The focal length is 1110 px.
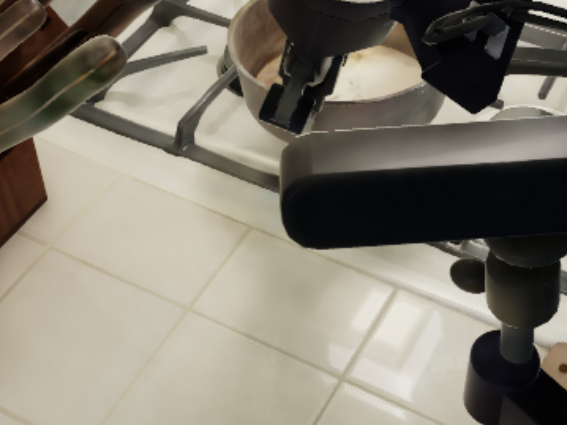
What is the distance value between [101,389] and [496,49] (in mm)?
316

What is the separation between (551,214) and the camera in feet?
1.206

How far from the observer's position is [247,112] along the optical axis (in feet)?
2.909

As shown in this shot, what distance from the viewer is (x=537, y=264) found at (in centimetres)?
37.8

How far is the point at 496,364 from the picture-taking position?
438mm

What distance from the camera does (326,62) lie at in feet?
1.997

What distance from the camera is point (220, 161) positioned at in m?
0.824

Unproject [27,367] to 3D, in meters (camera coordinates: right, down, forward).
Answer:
(-0.156, 0.094, 0.696)

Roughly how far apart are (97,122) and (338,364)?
0.970ft

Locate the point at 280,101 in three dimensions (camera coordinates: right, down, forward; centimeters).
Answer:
(-0.2, -6.2, 62.0)

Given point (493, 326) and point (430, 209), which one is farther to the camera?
point (493, 326)

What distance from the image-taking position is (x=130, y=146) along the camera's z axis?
845 mm

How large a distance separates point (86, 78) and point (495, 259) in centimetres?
20.1

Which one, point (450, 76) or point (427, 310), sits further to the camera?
point (427, 310)

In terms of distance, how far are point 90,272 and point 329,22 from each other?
26.6 cm

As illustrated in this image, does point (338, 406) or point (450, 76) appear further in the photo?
point (338, 406)

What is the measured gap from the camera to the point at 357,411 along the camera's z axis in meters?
0.668

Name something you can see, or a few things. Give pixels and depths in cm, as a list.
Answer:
- knife (51,95): 51.3 cm
- grate (89,111): 87.0 cm
